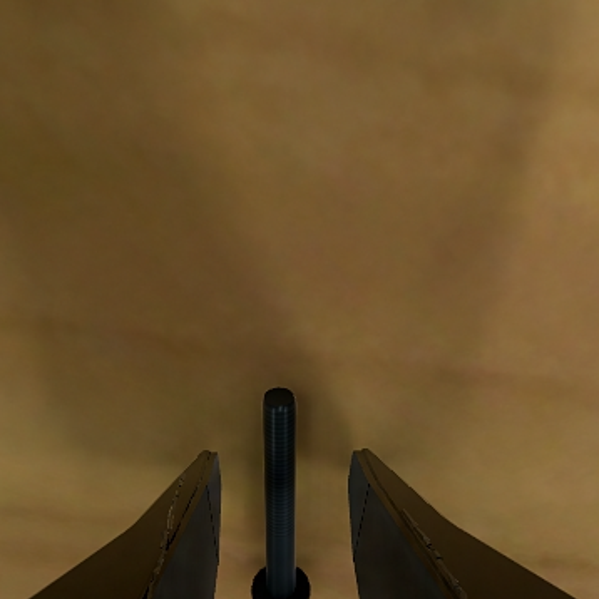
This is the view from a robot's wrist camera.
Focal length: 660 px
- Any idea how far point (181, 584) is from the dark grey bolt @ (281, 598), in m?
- 0.063 m
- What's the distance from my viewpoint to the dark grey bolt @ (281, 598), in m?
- 0.132 m
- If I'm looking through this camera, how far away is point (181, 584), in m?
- 0.076 m
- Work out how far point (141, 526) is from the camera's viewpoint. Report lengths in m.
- 0.077 m
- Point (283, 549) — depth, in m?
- 0.124 m
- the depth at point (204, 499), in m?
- 0.093 m
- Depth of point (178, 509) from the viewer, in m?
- 0.082 m
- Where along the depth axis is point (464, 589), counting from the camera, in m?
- 0.061 m
